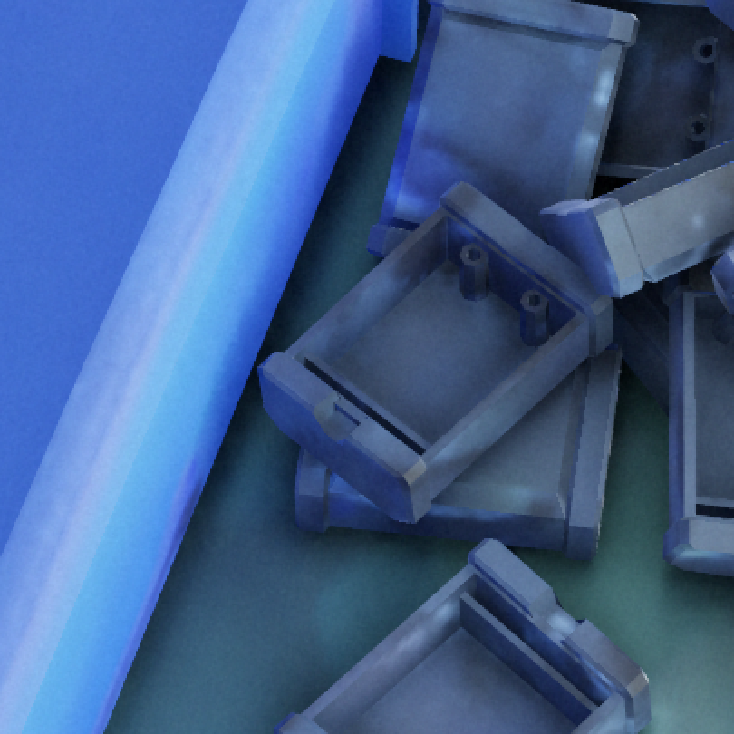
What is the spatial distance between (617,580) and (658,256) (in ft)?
0.163

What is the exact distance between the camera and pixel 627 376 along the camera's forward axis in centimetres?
63.4

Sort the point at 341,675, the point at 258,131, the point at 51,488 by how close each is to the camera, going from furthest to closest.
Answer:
the point at 341,675 → the point at 258,131 → the point at 51,488

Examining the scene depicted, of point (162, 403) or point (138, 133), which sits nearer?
point (162, 403)

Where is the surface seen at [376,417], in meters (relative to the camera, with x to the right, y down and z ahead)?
(0.001, 0.007, 0.606)

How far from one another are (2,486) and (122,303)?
0.278 ft

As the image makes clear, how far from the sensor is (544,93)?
62.8cm

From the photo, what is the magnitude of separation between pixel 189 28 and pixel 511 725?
0.136 metres

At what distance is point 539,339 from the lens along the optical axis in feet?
2.024

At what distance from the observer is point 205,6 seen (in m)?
0.672

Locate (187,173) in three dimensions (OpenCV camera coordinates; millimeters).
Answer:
(-24, -26, 556)

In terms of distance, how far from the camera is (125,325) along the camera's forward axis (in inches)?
21.39

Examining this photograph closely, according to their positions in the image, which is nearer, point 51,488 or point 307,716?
point 51,488

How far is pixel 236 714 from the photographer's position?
0.604m

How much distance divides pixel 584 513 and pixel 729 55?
7.8cm

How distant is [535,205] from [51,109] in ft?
0.274

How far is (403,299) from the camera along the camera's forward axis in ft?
2.045

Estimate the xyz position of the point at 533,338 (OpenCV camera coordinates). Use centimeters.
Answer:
(2.5, -0.4, 61.7)

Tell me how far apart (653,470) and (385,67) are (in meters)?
0.086

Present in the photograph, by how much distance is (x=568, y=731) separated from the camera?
1.962 feet

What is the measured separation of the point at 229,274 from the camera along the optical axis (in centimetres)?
60.0

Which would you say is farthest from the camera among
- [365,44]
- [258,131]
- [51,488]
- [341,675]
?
[365,44]

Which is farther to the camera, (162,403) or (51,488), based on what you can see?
(162,403)
